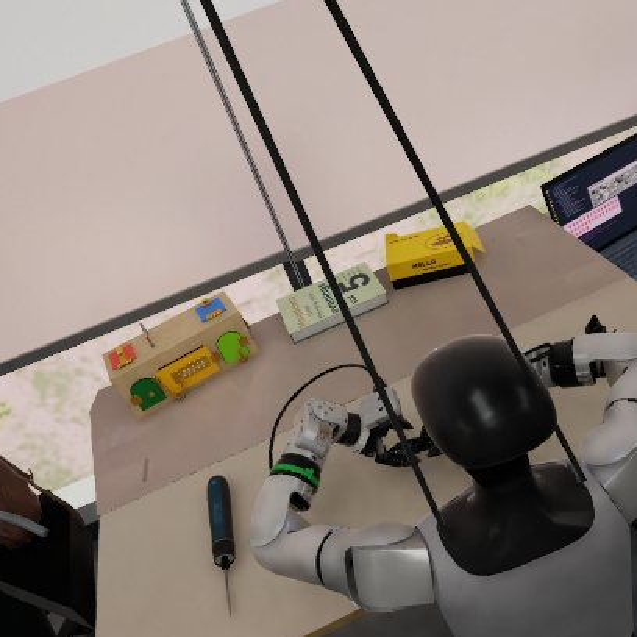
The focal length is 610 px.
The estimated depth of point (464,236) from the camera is 1436 millimeters.
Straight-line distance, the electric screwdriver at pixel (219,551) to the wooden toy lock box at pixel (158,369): 483 millimeters.
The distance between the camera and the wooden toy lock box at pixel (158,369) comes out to 1376 millimeters.
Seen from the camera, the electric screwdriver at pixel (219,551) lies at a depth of 1022 millimeters.
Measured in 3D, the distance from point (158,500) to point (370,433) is 512 millimeters.
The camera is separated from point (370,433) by 918 millimeters.
